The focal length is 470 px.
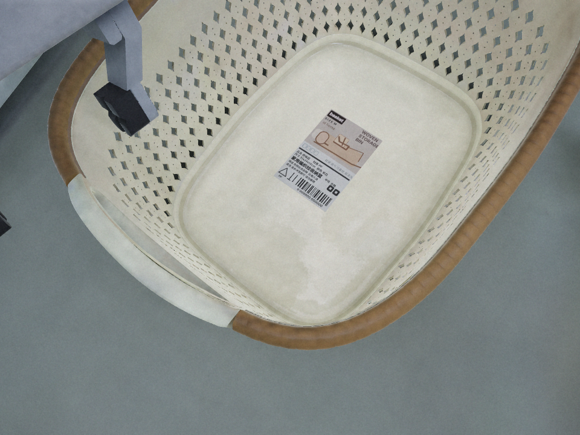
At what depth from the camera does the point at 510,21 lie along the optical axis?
1.073ft

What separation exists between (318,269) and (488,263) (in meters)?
0.13

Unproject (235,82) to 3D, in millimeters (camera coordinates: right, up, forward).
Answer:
(-46, 113, 394)

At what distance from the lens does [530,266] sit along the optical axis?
358 mm

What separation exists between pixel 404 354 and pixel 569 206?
17.2 centimetres

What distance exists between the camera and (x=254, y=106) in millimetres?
421

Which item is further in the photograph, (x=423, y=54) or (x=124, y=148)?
(x=423, y=54)

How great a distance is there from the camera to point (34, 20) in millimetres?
141

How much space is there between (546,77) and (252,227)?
0.730 feet

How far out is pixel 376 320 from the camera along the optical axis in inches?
7.93

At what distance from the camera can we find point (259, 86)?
417 mm

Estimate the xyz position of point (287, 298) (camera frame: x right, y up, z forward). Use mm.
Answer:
(-2, -62, 359)

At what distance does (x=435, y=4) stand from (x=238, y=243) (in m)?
0.24

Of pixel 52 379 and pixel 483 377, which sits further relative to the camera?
pixel 52 379

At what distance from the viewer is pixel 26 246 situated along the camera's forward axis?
1.307 feet

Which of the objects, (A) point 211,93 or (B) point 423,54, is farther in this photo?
(B) point 423,54

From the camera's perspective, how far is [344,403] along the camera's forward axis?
0.34 m
